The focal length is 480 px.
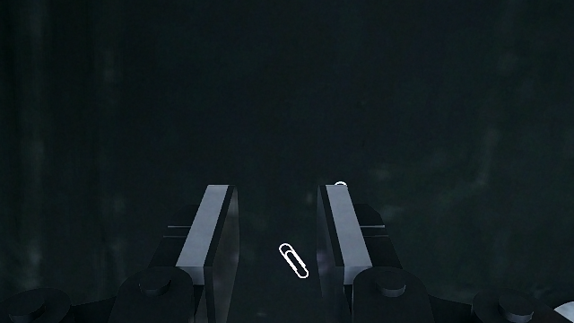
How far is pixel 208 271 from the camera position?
0.09m

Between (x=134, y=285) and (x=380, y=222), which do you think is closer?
(x=134, y=285)

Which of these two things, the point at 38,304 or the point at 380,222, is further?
the point at 380,222

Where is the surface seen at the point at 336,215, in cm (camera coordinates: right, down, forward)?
(1.1, 1.2, 10.3)

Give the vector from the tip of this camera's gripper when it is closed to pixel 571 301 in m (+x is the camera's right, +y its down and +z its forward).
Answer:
(0.182, 0.071, 0.183)

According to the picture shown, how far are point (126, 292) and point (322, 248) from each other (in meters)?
0.05

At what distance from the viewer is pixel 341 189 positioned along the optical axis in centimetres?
11.4

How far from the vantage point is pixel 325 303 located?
10.5 centimetres

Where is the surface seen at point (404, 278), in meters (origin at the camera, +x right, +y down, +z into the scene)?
(0.020, 0.020, 0.081)

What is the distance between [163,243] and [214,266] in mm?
17

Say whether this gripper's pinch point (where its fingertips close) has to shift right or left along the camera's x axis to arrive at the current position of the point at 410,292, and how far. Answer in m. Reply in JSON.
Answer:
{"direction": "right", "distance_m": 0.022}

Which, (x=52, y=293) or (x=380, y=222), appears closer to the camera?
(x=52, y=293)

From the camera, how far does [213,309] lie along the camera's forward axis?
89 millimetres

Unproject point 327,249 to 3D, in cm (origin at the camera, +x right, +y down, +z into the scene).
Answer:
(0.8, 1.8, 9.9)

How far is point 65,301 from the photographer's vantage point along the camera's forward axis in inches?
2.96

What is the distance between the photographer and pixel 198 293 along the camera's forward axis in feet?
0.28

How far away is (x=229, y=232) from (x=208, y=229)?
0.01 m

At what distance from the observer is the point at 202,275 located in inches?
3.40

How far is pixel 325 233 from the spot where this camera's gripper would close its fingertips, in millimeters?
17

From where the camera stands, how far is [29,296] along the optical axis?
74 millimetres

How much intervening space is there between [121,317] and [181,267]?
0.051 feet

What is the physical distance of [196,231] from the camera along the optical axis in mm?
97

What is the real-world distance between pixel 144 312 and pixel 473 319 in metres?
0.05

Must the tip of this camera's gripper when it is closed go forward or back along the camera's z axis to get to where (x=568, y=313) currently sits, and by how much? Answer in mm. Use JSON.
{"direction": "forward", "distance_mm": 177}
